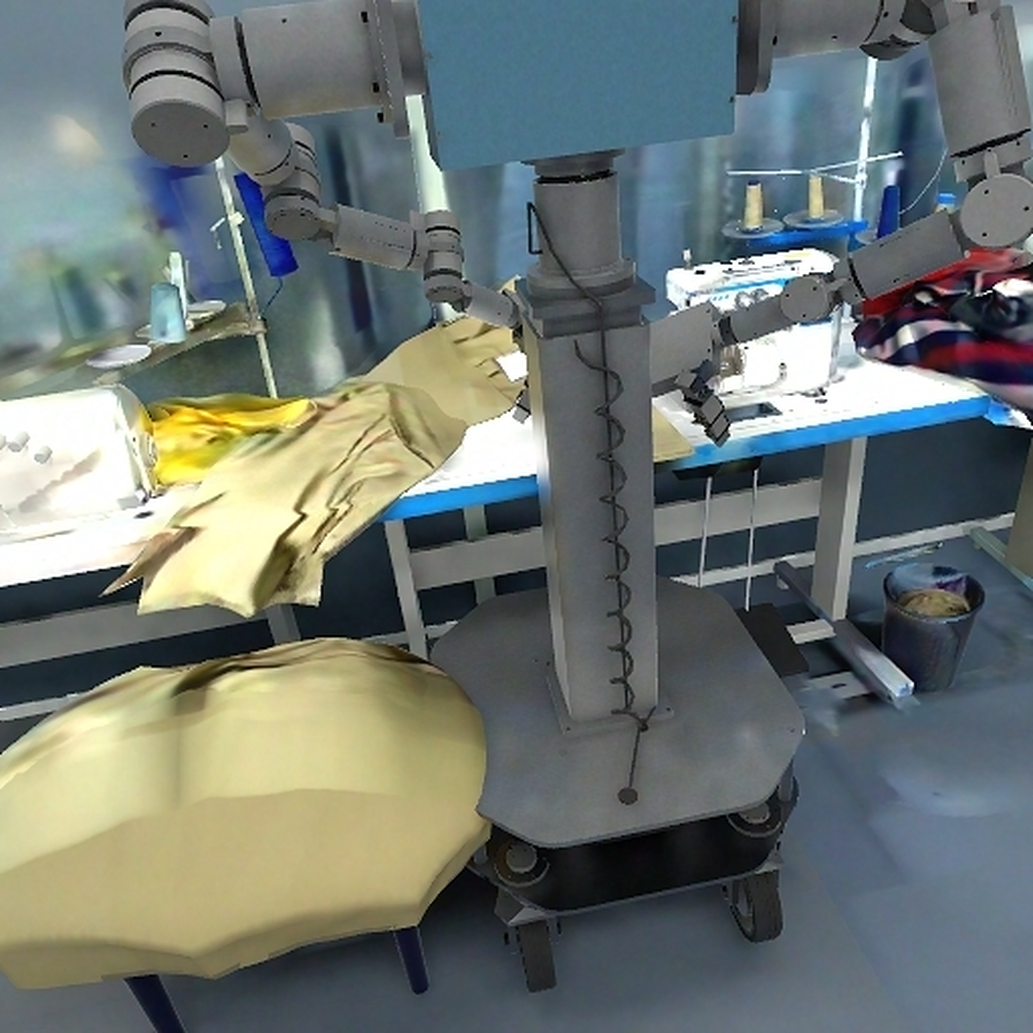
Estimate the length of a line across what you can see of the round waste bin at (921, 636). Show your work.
Actual span ≈ 28.5 cm
Opposite edges: (930, 691), (935, 565)
Span in the image = sqrt((935 - 930)^2 + (691 - 565)^2) = 126 px
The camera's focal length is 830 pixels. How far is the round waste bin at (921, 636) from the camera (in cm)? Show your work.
Distance = focal length * actual span / span in the image = 830 * 28.5 / 126 = 187.7 cm
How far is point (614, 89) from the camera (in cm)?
85.9
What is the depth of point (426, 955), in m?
1.436
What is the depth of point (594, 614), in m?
1.197
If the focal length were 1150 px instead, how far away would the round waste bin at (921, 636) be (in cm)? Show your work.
Distance = focal length * actual span / span in the image = 1150 * 28.5 / 126 = 260.1 cm
